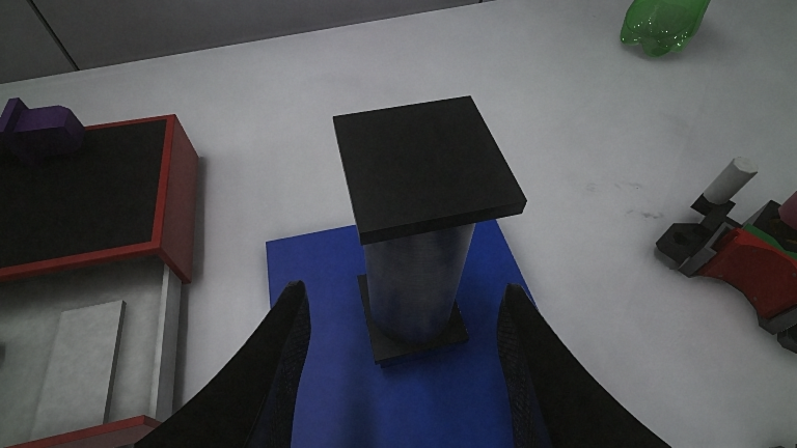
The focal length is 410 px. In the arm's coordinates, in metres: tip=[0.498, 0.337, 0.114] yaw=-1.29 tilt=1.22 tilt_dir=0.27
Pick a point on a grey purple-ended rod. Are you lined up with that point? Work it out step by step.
Grey purple-ended rod: pixel (29, 132)
Where the gripper would land if lowered straight down: (401, 352)
Error right in the picture ≈ -0.209 m
Error up in the picture ≈ 0.115 m
Picture right, in the arm's axes = (cos(yaw), sin(yaw)) = (cos(-1.29), sin(-1.29)) = (0.277, -0.961)
Picture up, in the arm's axes = (-sin(yaw), cos(yaw)) = (0.961, 0.277)
Move = error right × picture right + error up × picture up = -0.209 × (0.277, -0.961) + 0.115 × (0.961, 0.277) = (0.053, 0.233) m
Goal = tip + move = (0.498, 0.337) + (0.053, 0.233) = (0.551, 0.570) m
Distance to move = √(0.053² + 0.233²) = 0.239 m
Lined up (within 0.02 m)? 0.239 ≥ 0.02, so no
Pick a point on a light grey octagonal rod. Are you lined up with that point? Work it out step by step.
Light grey octagonal rod: pixel (717, 193)
Where the gripper would land if lowered straight down: (401, 352)
Error right in the picture ≈ 0.191 m
Error up in the picture ≈ 0.096 m
Picture right, in the arm's axes = (cos(yaw), sin(yaw)) = (cos(-1.29), sin(-1.29)) = (0.277, -0.961)
Picture up, in the arm's axes = (-sin(yaw), cos(yaw)) = (0.961, 0.277)
Move = error right × picture right + error up × picture up = 0.191 × (0.277, -0.961) + 0.096 × (0.961, 0.277) = (0.145, -0.157) m
Goal = tip + move = (0.498, 0.337) + (0.145, -0.157) = (0.643, 0.180) m
Distance to move = √(0.145² + (-0.157)²) = 0.214 m
Lined up (within 0.02 m)? 0.214 ≥ 0.02, so no
